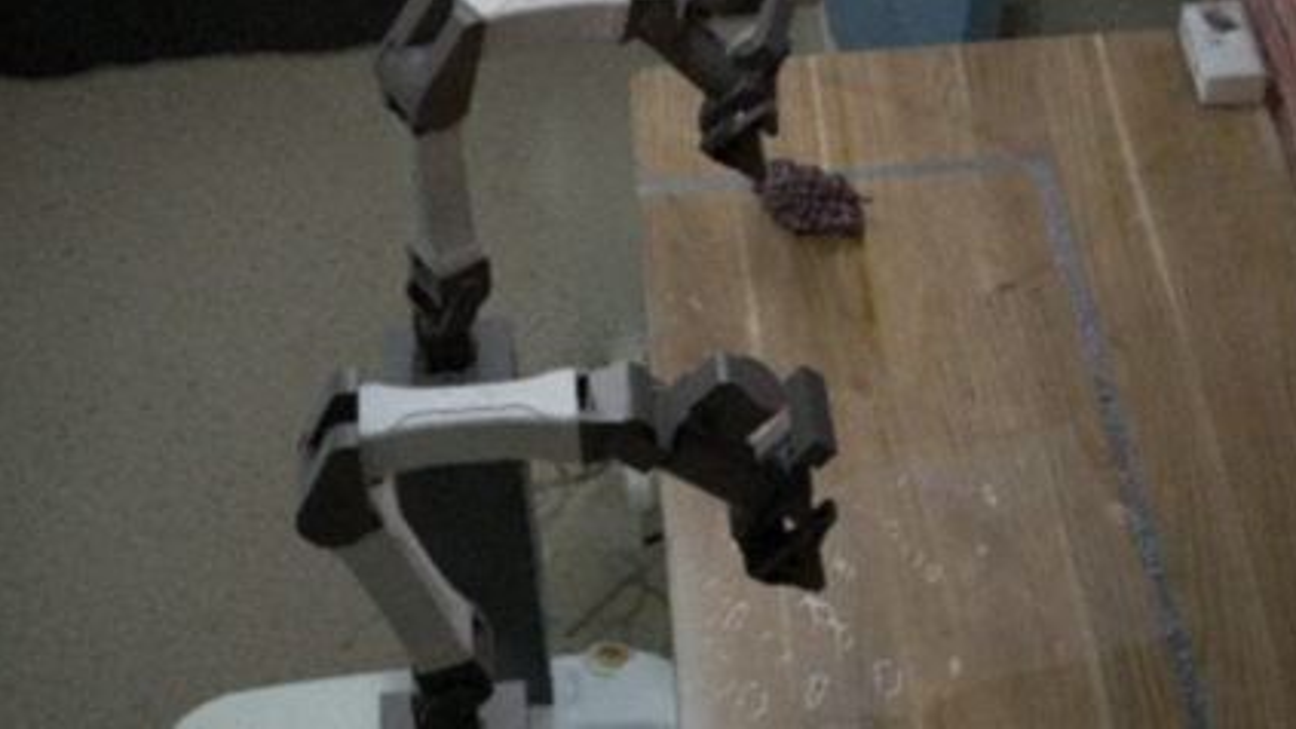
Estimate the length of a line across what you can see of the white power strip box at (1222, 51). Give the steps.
Real span: about 8.0 cm
Edge pixels: (1189, 62), (1255, 41)
Span in the image = sqrt((1255 - 1189)^2 + (62 - 41)^2) = 69 px
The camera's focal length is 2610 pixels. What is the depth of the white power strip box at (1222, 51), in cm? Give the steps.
Distance = focal length * real span / span in the image = 2610 * 8.0 / 69 = 302.6 cm
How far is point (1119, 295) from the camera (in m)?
2.820
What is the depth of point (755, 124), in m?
2.720
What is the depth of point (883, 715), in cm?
244.0
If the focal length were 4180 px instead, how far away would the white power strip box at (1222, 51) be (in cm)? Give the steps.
Distance = focal length * real span / span in the image = 4180 * 8.0 / 69 = 484.6 cm
